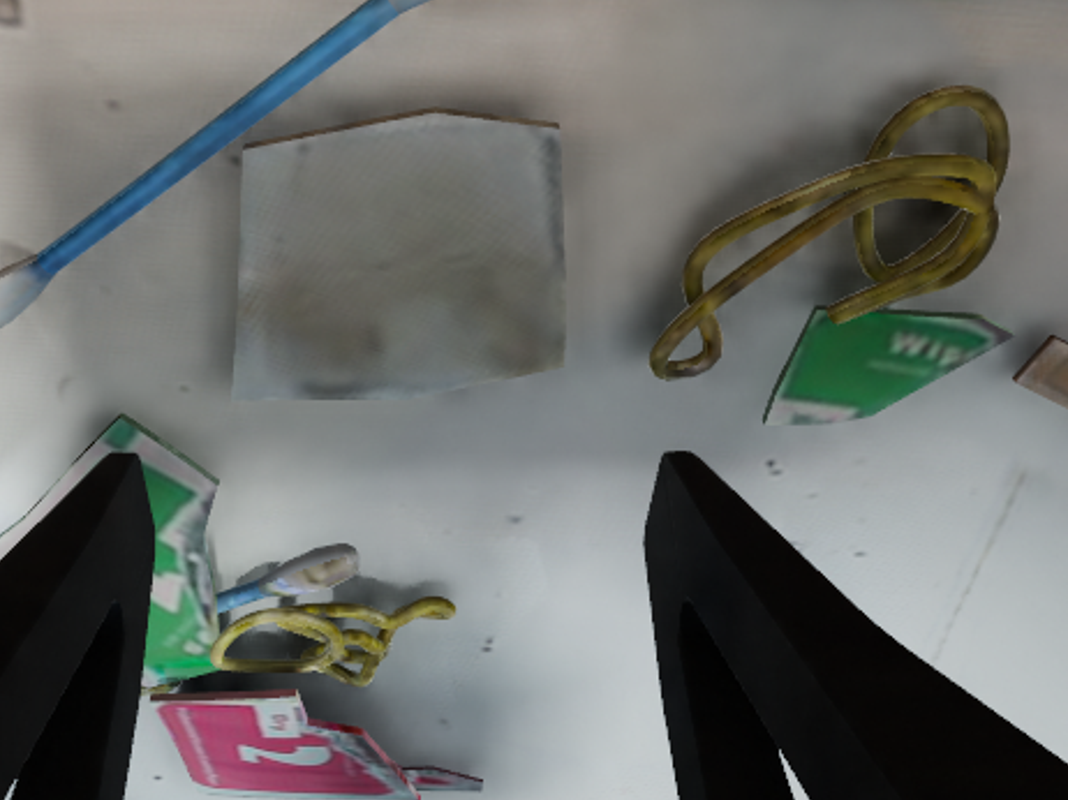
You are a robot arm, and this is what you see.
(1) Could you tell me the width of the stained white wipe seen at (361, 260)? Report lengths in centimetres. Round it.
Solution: roughly 4 centimeters
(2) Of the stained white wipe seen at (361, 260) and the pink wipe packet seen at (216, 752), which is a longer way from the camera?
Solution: The more distant is the pink wipe packet.
